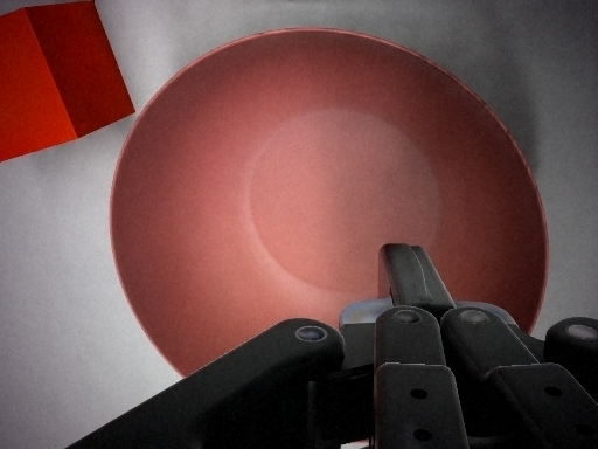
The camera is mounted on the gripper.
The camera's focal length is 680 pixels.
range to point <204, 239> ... 322mm
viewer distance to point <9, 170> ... 355mm
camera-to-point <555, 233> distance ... 299mm
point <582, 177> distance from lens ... 288mm
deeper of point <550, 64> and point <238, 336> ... Point <238, 336>
